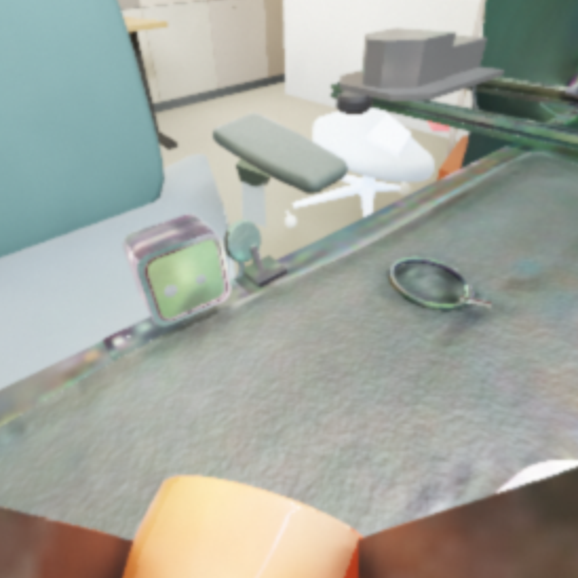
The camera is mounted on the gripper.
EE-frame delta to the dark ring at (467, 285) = 5 inches to the right, then 1 inch up, then 7 inches forward.
